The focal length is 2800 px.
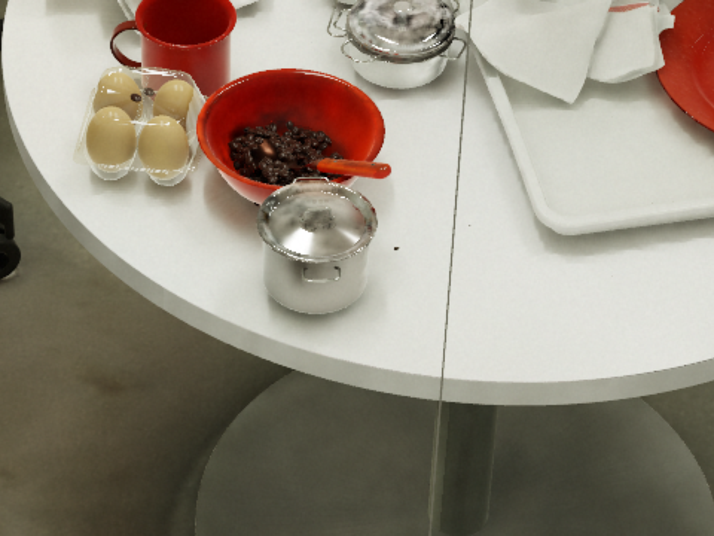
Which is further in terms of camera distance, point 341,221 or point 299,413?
point 299,413

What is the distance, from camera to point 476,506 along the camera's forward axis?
3064 millimetres

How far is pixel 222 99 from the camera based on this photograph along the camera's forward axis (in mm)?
2456

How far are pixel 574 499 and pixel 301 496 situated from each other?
0.31 metres

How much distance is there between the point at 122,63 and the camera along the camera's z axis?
2.54 m

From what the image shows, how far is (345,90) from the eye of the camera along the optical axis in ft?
8.10

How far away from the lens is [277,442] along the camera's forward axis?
3190mm

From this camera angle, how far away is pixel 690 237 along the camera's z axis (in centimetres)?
242.4

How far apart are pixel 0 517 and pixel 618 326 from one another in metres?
1.01

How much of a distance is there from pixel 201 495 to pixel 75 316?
33.5cm

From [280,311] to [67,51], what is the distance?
0.39m

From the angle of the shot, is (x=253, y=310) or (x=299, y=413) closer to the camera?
(x=253, y=310)

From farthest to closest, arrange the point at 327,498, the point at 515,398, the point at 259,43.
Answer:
the point at 327,498, the point at 259,43, the point at 515,398

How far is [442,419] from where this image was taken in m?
2.98

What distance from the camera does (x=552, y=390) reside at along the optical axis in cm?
229.7

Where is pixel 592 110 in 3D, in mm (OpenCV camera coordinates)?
(214, -142, 2539)

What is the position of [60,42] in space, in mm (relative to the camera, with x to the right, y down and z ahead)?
(-275, -209, 2590)
